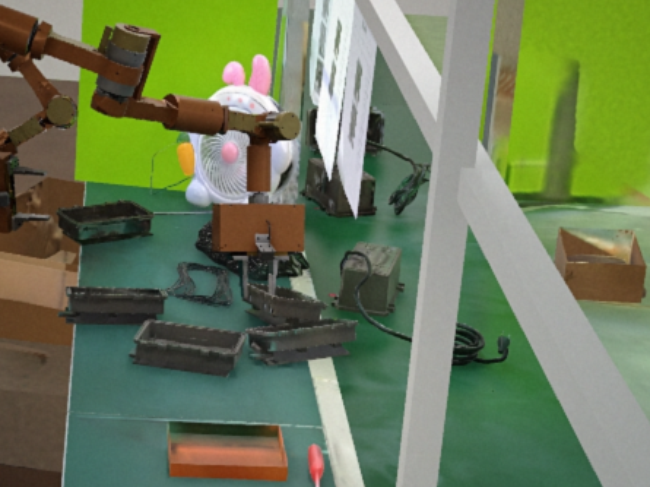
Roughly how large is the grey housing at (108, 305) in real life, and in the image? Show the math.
Actual size ≈ 16.7 cm
Edge pixels: (67, 305), (163, 307)
Apparent size = √((163 − 67)² + (307 − 305)²) = 96 px
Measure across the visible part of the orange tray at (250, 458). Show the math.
Actual size ≈ 17.8 cm
Edge pixels: (168, 449), (286, 453)
Apparent size = √((286 − 168)² + (453 − 449)²) = 118 px
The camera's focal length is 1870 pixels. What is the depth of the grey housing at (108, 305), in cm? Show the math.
Depth = focal length × actual size ÷ apparent size = 1870 × 16.7 ÷ 96 = 325.3 cm
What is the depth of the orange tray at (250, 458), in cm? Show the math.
Depth = focal length × actual size ÷ apparent size = 1870 × 17.8 ÷ 118 = 282.1 cm
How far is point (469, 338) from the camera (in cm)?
327.6
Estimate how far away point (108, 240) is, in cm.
367.8
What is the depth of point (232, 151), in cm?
380.6
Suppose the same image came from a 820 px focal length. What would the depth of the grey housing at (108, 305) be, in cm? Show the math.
Depth = focal length × actual size ÷ apparent size = 820 × 16.7 ÷ 96 = 142.6 cm
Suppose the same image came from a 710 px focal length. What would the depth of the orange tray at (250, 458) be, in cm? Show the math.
Depth = focal length × actual size ÷ apparent size = 710 × 17.8 ÷ 118 = 107.1 cm
